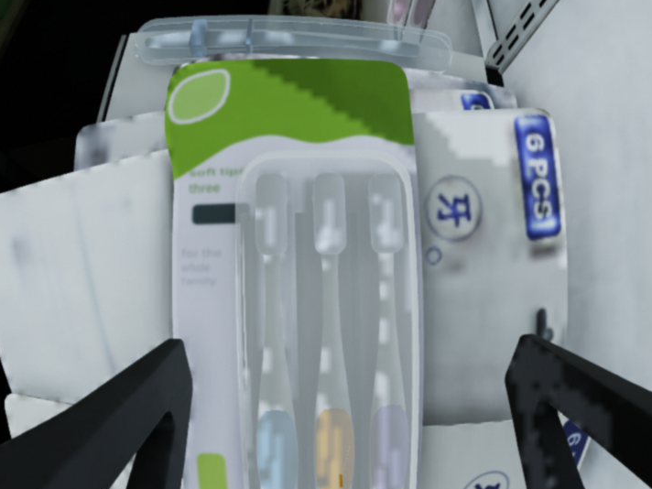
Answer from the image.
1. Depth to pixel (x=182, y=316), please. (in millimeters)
120
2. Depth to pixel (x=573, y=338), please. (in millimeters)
185
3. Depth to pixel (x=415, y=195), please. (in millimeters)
132
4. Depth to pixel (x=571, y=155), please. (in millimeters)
199
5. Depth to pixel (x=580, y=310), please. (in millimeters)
183
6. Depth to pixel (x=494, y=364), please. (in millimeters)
152
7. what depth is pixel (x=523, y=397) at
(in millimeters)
78
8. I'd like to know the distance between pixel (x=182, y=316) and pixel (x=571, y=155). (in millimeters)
208
